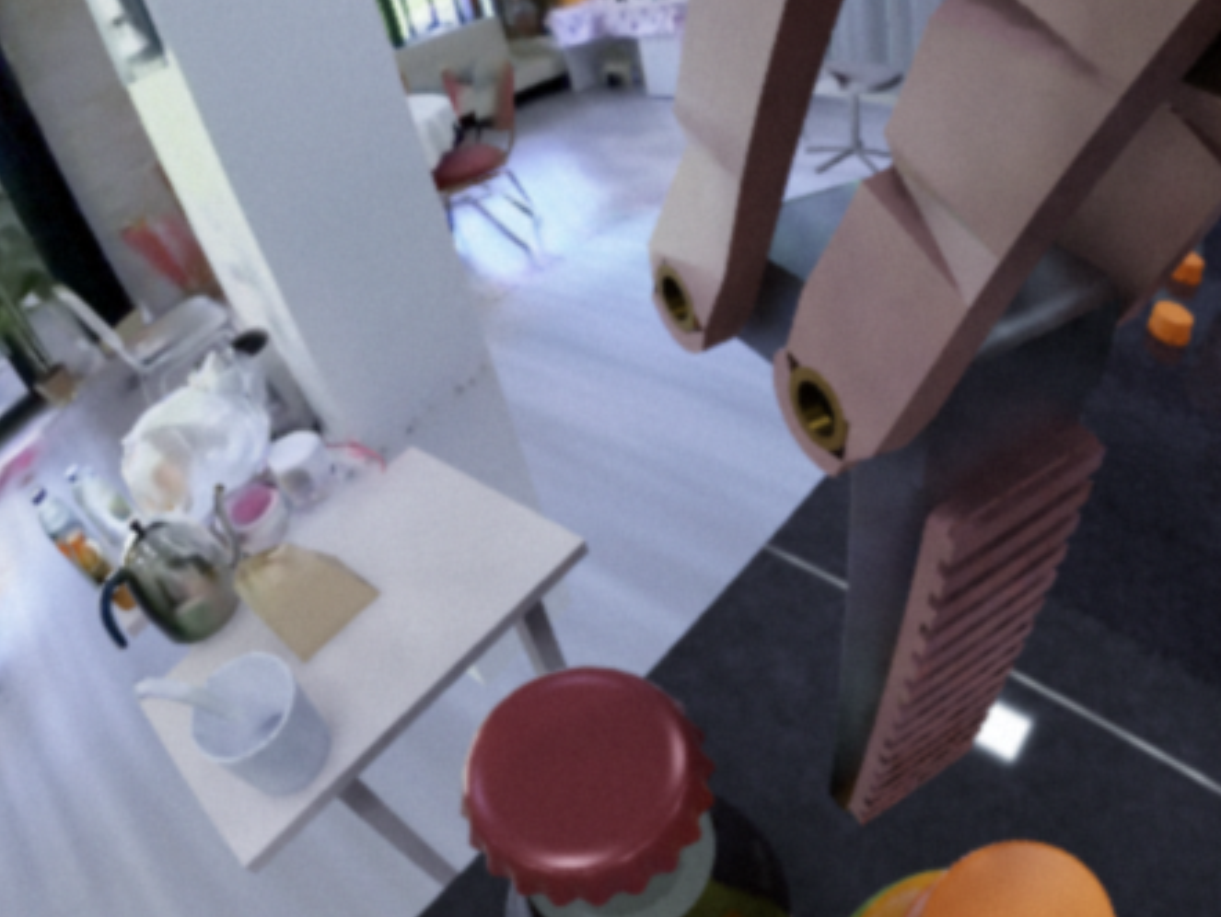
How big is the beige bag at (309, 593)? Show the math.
Actual span ≈ 14.1 cm
Opposite edges: (267, 549), (342, 628)
Apparent span = √((342 - 267)² + (628 - 549)²) = 109 px
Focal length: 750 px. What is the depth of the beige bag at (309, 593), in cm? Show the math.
Depth = focal length · actual span / apparent span = 750 · 14.1 / 109 = 97.0 cm
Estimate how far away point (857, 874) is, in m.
0.236
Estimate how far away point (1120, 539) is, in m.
0.296
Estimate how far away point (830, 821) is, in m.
0.251
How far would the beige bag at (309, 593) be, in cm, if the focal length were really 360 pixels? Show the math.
Depth = focal length · actual span / apparent span = 360 · 14.1 / 109 = 46.6 cm
